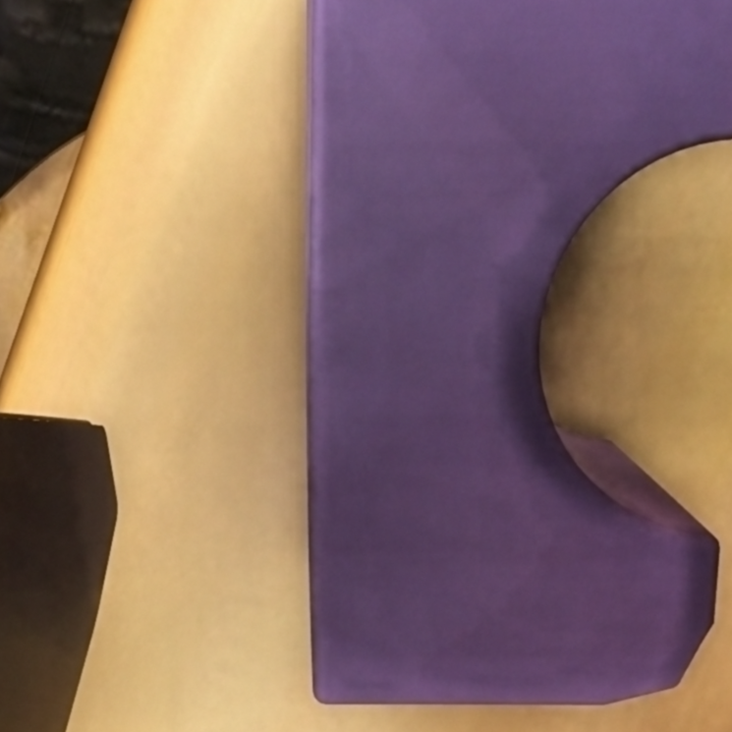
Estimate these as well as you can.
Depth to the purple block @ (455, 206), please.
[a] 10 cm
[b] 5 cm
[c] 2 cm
a
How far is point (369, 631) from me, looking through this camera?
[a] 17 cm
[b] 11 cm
b
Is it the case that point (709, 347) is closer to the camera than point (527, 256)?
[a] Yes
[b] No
b
